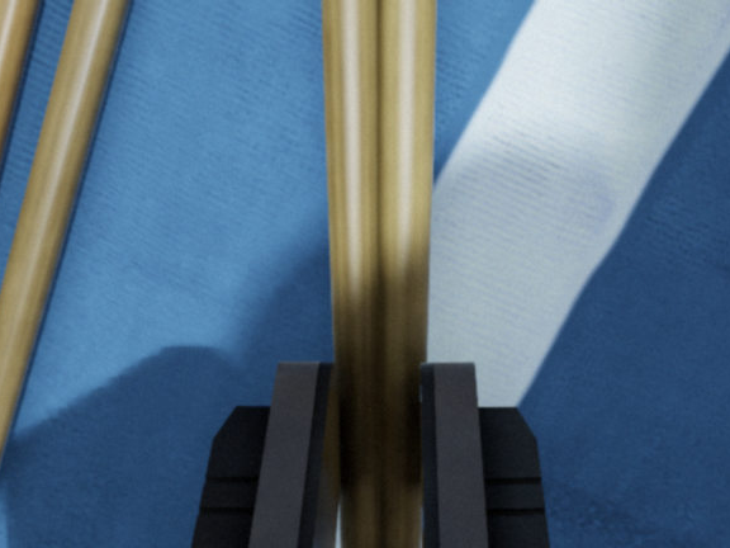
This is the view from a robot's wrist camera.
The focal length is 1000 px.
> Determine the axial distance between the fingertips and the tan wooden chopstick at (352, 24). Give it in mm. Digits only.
29
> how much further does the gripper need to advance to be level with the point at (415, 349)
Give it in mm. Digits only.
11
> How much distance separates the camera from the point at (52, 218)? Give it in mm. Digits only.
153
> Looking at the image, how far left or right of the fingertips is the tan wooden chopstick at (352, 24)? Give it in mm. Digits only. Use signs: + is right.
-3
